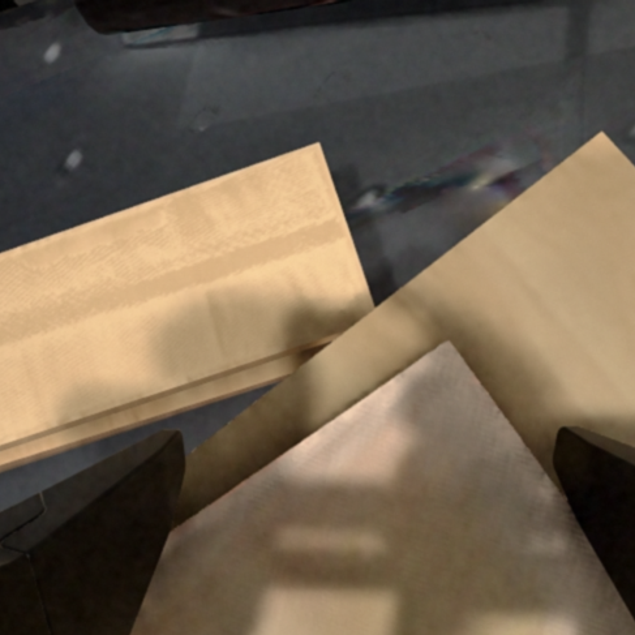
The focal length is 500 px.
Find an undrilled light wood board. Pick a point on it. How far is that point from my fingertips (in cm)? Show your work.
Where the fingertips would meet: pixel (372, 449), depth ≈ 11.6 cm
Undrilled light wood board: pixel (209, 297), depth ≈ 23.1 cm
Ahead = object depth - fingertip depth = 23.1 - 11.6 = 11.5 cm
Right of the fingertips ≈ -6.9 cm
Down from the fingertips ≈ -5.3 cm
Distance = sqrt(ahead^2 + right^2 + down^2) = sqrt(11.5^2 + (-6.9)^2 + (-5.3)^2) = 14.4 cm
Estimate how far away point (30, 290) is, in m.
0.237
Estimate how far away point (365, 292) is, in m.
0.226
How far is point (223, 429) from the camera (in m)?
0.133
